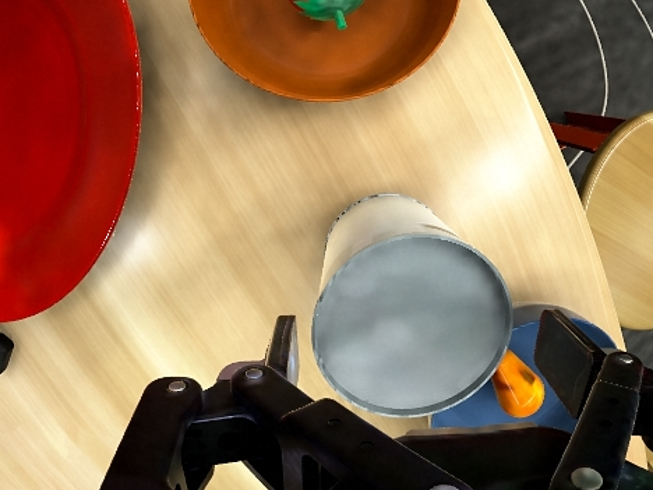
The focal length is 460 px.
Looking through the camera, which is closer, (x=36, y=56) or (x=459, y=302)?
(x=459, y=302)

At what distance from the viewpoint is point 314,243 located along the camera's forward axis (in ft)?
0.821

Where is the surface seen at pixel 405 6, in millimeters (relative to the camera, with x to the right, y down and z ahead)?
(41, -120, 210)

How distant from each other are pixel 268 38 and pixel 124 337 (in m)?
0.197

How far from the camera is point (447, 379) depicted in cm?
16.9

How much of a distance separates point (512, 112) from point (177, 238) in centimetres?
19.7

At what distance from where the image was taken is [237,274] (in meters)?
0.256

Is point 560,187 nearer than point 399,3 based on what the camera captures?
No

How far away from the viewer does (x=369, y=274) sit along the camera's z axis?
0.157 meters

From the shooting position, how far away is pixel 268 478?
4.00 inches

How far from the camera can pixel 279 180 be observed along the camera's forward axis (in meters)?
0.241

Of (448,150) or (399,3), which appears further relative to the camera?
(448,150)

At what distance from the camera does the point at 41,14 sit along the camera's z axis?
20.9 centimetres

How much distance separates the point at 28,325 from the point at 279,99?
0.746ft

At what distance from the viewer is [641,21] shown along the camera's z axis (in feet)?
3.404

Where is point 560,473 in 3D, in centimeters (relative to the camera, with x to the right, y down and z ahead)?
(4.0, 3.9, 6.5)

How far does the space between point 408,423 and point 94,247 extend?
21.8 centimetres
